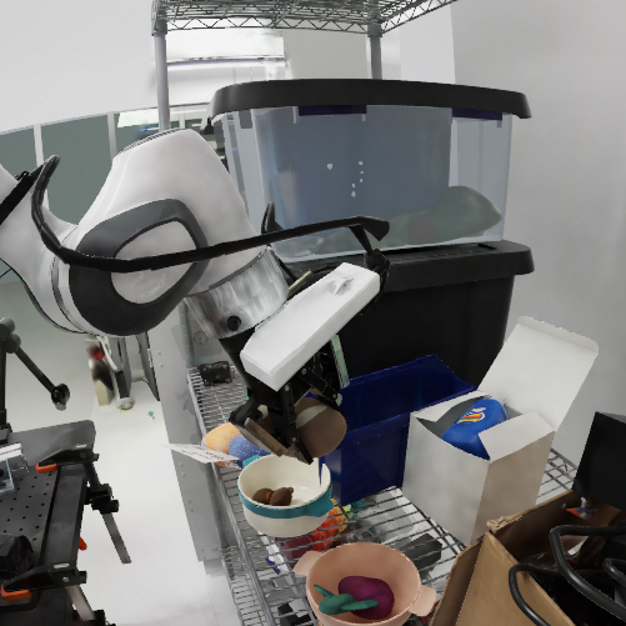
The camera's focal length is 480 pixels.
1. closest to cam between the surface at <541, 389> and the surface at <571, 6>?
The surface at <541, 389>, it seems.
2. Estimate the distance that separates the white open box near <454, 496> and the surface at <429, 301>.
Around 35.8 cm.
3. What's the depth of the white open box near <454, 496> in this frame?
54.4 cm.
